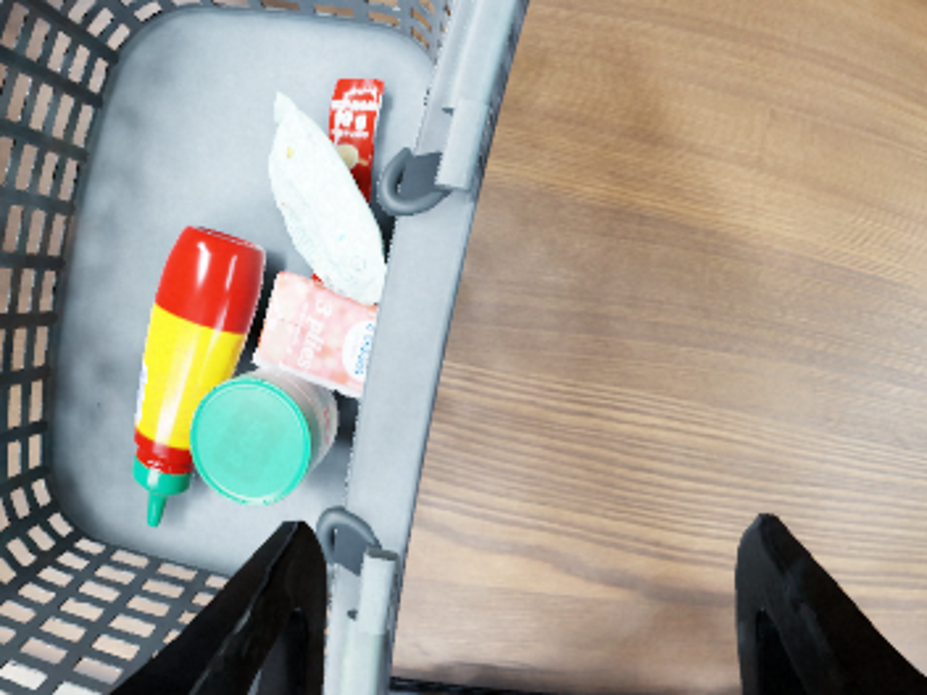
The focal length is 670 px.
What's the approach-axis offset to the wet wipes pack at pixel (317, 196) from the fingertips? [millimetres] Approx. 244 millimetres
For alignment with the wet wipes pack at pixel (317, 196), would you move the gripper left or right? Left
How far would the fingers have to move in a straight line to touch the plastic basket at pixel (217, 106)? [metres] Approx. 0.388 metres
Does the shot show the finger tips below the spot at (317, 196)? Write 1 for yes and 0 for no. 1
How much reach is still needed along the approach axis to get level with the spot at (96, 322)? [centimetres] Approx. 24.3 centimetres
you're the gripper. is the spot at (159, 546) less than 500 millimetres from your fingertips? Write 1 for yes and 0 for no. 1
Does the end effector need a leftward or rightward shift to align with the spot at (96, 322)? Left
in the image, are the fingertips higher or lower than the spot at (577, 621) Higher
